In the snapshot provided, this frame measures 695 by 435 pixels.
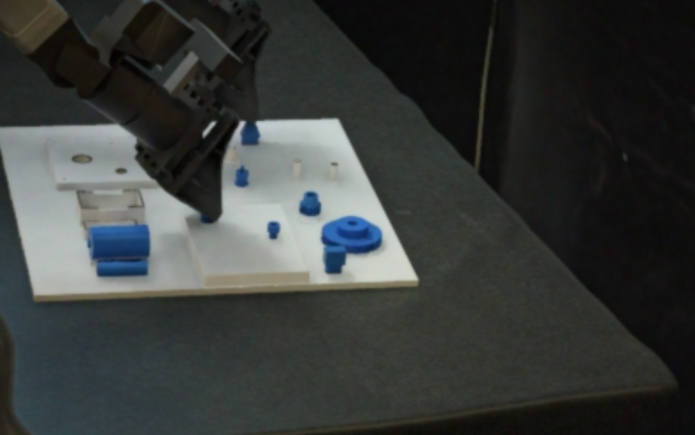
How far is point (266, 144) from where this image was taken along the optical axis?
112.79 inches

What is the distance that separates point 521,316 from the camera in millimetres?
2569

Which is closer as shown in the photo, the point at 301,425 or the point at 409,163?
the point at 301,425

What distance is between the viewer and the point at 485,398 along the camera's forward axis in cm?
242.4

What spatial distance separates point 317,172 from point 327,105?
0.628ft

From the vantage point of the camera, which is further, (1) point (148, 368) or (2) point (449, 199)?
(2) point (449, 199)

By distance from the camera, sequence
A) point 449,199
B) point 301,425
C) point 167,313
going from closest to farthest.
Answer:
point 301,425 < point 167,313 < point 449,199

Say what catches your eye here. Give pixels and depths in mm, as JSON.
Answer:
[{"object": "large blue cylinder", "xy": [112, 247], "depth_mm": 2580}, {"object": "large blue gear", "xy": [354, 235], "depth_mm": 2653}, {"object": "blue rod", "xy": [107, 268], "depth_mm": 2558}, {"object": "blue rectangular block", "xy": [331, 261], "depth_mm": 2596}]

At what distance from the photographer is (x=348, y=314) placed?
254.8cm

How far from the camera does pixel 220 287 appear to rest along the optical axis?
256.4cm

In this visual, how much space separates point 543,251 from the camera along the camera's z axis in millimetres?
2691

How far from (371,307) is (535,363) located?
0.181 meters

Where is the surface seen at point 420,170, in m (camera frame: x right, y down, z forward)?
(0.080, -0.051, 2.850)

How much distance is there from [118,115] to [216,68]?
0.106 m

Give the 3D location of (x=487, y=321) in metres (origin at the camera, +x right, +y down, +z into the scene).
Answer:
(0.137, 0.102, 2.555)

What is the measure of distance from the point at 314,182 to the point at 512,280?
0.275m

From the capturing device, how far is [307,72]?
10.061 feet

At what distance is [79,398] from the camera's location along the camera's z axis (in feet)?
7.797
